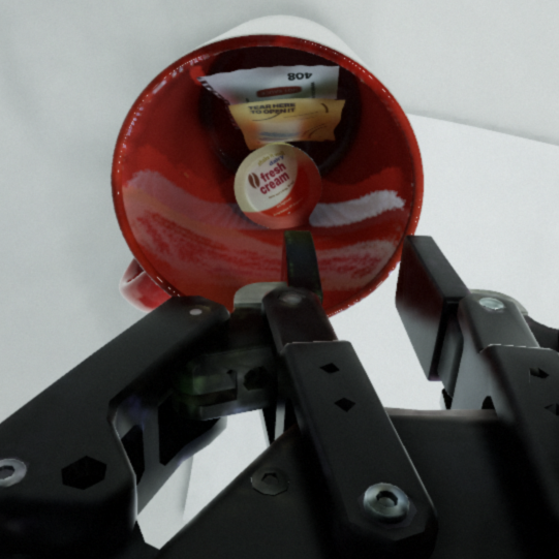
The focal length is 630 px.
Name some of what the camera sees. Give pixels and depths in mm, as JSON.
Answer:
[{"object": "yellow packet", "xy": [270, 128], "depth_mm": 232}]

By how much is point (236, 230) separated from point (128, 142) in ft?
0.251

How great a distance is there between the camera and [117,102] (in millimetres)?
279

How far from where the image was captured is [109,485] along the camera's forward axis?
78 millimetres

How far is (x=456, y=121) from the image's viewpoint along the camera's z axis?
279 millimetres

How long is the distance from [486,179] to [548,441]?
22.5cm

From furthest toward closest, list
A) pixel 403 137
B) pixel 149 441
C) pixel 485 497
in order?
pixel 403 137
pixel 149 441
pixel 485 497

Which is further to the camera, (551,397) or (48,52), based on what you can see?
(48,52)

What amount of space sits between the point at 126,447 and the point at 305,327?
0.121 ft

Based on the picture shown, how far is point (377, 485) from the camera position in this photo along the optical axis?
73mm

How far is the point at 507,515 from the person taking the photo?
8.1 cm

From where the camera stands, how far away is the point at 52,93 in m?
0.278

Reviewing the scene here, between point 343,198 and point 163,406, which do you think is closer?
point 163,406

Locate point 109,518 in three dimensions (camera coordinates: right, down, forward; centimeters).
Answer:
(-2.1, 2.9, 7.6)

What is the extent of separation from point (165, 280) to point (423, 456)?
12.2 cm

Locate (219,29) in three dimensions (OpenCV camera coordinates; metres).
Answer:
(-0.025, -0.104, 0.263)

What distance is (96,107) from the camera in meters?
0.281

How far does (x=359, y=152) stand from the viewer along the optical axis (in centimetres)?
26.1
